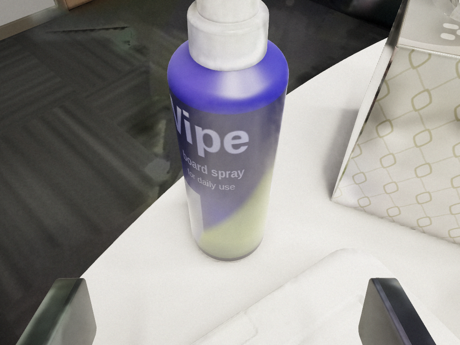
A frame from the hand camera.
Along the approach vector, what's the offset from the TCP to the spray bottle near 214,121 (meters)? Leave out the unit.
Answer: 0.050
Sighting down the gripper, is the spray bottle near 214,121 within 0.015 m of that line? Reply YES or NO.
Answer: NO.
How deep is the spot at 373,195 relative to the fingertips, in the gripper's pointing direction (meters)? Leave out the unit.
Answer: 0.129
Robot, is the spot at 441,87 under 0.19 m from your finger tips? Reply YES or NO.
Answer: YES.
What two moves in the plane normal to the approach direction would put the TCP in line with the spot at 220,171 (meters)?
Answer: 0.004 to the left, then 0.004 up
